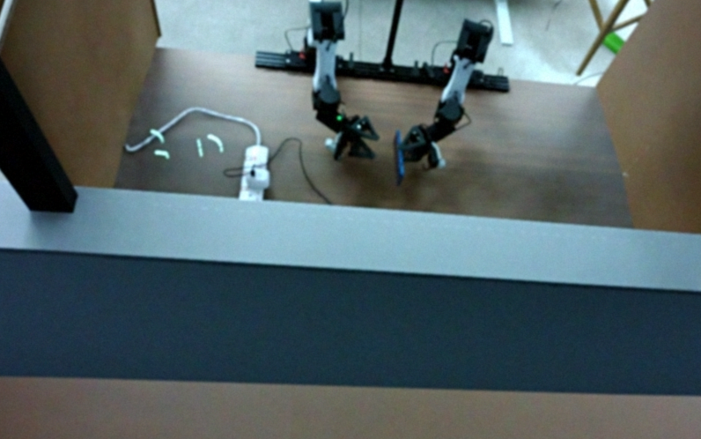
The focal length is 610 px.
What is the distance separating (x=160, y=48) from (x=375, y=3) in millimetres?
1602

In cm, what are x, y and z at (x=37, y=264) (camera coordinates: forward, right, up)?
(138.5, -68.6, -10.0)

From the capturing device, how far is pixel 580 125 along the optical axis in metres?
2.14

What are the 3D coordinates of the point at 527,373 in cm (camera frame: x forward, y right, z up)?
(214.8, 63.5, -55.0)

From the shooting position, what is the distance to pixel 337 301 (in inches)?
61.16

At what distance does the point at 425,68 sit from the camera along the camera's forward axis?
2.15 metres

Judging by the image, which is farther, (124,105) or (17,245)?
(124,105)

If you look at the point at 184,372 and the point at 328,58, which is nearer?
the point at 328,58

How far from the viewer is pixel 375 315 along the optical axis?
5.366 ft

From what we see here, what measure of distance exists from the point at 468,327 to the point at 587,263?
0.41 m

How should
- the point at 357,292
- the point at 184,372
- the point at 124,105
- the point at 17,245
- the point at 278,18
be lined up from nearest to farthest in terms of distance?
1. the point at 17,245
2. the point at 357,292
3. the point at 124,105
4. the point at 184,372
5. the point at 278,18

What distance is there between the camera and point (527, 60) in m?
3.29

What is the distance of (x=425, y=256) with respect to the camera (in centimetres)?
140.5

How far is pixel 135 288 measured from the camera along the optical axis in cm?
149.8

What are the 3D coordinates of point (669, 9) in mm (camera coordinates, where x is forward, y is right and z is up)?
(1817, 964, 635)

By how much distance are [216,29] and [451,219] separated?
7.080 feet

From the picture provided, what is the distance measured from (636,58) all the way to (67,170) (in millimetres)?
1729

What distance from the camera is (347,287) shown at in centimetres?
146.9

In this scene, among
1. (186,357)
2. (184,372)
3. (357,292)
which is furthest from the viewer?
(184,372)

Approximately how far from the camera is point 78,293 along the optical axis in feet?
5.04

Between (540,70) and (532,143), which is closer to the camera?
(532,143)

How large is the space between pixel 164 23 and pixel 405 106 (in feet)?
5.39

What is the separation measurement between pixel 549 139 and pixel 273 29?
1701 millimetres
